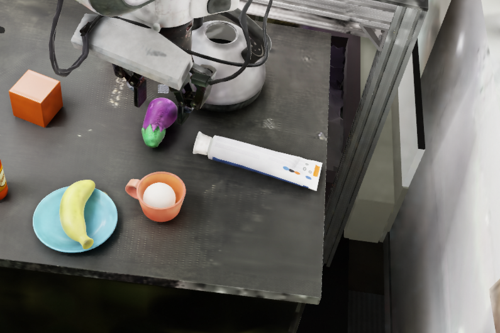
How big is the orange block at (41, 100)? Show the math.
Physical size ≈ 7.1 cm
Edges: (11, 88), (61, 108)
Apparent size = √((61 − 11)² + (108 − 88)²) = 54 px
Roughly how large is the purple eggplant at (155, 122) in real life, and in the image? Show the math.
Physical size ≈ 6.8 cm
Edges: (144, 140), (170, 99)
Apparent size = √((170 − 144)² + (140 − 99)²) = 49 px
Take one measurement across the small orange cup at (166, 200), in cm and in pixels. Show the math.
Physical size ≈ 6.2 cm
Edges: (146, 176), (177, 214)
Apparent size = √((177 − 146)² + (214 − 176)²) = 49 px
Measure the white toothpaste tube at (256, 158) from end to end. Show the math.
Physical size ≈ 15.5 cm
Edges: (208, 145), (319, 176)
Apparent size = √((319 − 208)² + (176 − 145)²) = 115 px
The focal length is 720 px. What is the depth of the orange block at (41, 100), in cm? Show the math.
Depth = focal length × physical size / apparent size = 720 × 7.1 / 54 = 94.7 cm
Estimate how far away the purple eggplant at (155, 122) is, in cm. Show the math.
Depth = focal length × physical size / apparent size = 720 × 6.8 / 49 = 99.9 cm
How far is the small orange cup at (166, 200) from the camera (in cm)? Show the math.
Depth = focal length × physical size / apparent size = 720 × 6.2 / 49 = 91.1 cm
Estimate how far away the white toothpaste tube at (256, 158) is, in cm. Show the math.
Depth = focal length × physical size / apparent size = 720 × 15.5 / 115 = 97.0 cm
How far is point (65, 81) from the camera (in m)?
1.026
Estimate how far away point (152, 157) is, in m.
0.971
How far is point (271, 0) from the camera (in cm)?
89.2
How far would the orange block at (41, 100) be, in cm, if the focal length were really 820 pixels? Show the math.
Depth = focal length × physical size / apparent size = 820 × 7.1 / 54 = 107.8 cm
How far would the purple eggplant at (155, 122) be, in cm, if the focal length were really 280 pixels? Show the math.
Depth = focal length × physical size / apparent size = 280 × 6.8 / 49 = 38.9 cm
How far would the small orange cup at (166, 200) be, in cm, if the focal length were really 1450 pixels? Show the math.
Depth = focal length × physical size / apparent size = 1450 × 6.2 / 49 = 183.5 cm
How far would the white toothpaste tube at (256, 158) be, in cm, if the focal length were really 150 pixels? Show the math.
Depth = focal length × physical size / apparent size = 150 × 15.5 / 115 = 20.2 cm
